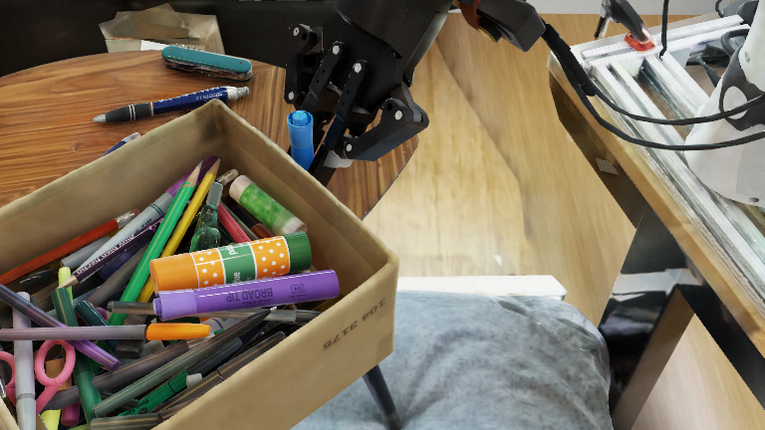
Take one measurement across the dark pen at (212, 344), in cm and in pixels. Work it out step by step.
True size ≈ 12.4 cm
Endpoints: (95, 413), (276, 307)
Size in the image = √((276 − 95)² + (413 − 307)²) = 210 px
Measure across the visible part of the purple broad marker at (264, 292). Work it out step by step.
True size ≈ 9.3 cm
Endpoints: (196, 303), (338, 282)
Size in the image = √((338 − 196)² + (303 − 282)²) = 144 px
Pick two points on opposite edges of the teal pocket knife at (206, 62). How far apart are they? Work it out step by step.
True size ≈ 8.9 cm
Endpoints: (161, 54), (251, 71)
Size in the image = √((251 − 161)² + (71 − 54)²) = 92 px
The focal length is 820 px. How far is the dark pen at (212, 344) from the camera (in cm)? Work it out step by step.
Distance = focal length × true size ÷ size in the image = 820 × 12.4 ÷ 210 = 48.4 cm
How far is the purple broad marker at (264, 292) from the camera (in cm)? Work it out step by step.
Distance = focal length × true size ÷ size in the image = 820 × 9.3 ÷ 144 = 53.0 cm
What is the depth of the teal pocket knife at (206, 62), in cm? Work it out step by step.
Distance = focal length × true size ÷ size in the image = 820 × 8.9 ÷ 92 = 79.3 cm
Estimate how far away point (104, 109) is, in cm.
75.1
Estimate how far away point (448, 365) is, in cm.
113.4
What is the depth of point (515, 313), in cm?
121.8
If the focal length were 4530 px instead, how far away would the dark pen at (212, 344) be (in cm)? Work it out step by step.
Distance = focal length × true size ÷ size in the image = 4530 × 12.4 ÷ 210 = 267.5 cm
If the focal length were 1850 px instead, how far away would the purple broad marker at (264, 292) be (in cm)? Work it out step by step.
Distance = focal length × true size ÷ size in the image = 1850 × 9.3 ÷ 144 = 119.5 cm
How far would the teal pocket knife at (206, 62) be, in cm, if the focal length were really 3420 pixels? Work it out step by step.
Distance = focal length × true size ÷ size in the image = 3420 × 8.9 ÷ 92 = 330.8 cm
